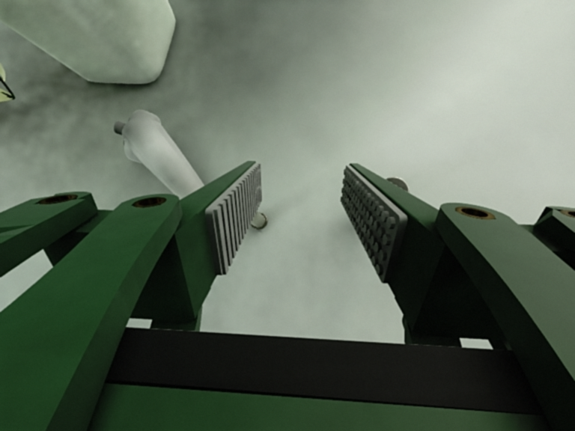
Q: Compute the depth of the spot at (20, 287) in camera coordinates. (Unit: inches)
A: 9 inches.
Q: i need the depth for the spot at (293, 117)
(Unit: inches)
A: 9 inches.
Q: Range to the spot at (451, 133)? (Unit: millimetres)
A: 216 millimetres.
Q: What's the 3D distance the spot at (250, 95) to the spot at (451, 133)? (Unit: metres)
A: 0.23 metres.
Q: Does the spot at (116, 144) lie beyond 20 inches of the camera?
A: No.
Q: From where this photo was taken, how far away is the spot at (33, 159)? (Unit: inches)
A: 11 inches.
